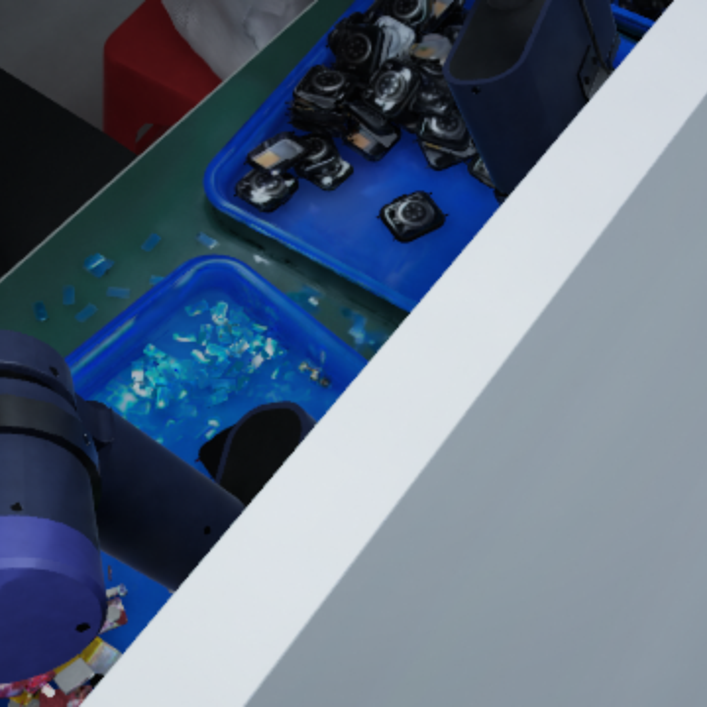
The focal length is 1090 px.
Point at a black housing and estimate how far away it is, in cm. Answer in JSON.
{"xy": [360, 48], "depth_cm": 84.1}
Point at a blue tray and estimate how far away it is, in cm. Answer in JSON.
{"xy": [326, 381], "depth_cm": 73.4}
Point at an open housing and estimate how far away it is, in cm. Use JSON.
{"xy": [262, 160], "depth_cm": 81.1}
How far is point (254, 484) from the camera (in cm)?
49.8
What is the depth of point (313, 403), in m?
0.725
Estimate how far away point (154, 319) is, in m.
0.733
